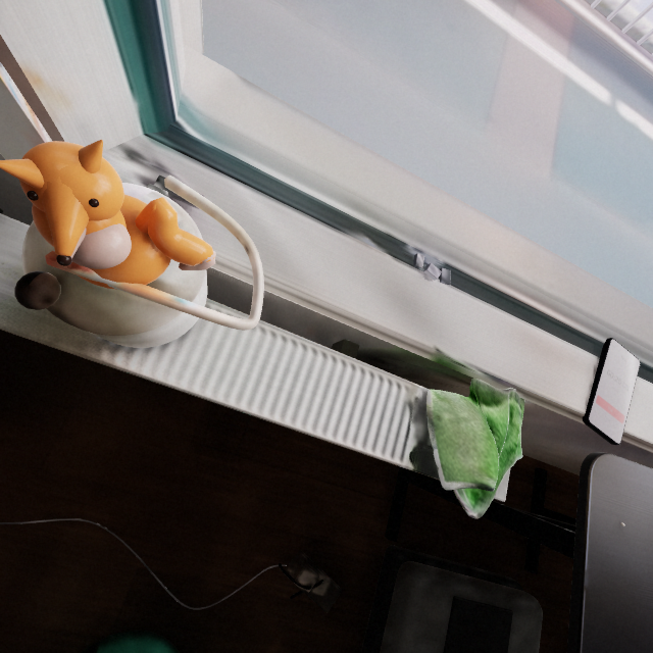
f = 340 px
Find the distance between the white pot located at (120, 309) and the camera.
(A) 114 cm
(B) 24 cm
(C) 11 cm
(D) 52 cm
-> (B)
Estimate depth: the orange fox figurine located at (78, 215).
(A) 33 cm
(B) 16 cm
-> (B)
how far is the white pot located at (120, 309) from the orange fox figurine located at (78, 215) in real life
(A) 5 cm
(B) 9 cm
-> (B)
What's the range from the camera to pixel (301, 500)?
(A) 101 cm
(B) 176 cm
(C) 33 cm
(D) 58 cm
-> (A)
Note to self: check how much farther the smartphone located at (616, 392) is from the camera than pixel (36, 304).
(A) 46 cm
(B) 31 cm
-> (B)
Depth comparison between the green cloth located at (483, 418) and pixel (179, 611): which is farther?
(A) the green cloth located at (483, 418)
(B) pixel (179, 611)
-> (B)
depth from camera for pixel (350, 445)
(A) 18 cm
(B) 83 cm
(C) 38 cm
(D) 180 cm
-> (C)
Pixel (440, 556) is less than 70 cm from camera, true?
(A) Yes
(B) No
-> (B)
